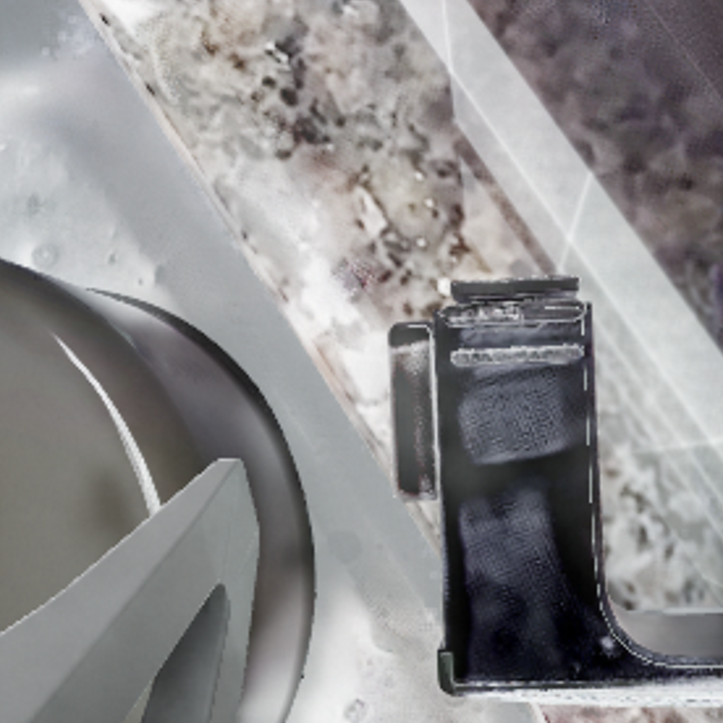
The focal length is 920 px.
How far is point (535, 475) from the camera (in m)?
0.153
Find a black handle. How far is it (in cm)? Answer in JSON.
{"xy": [454, 399], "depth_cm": 15.4}
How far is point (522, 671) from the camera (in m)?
0.150
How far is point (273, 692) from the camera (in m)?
0.292
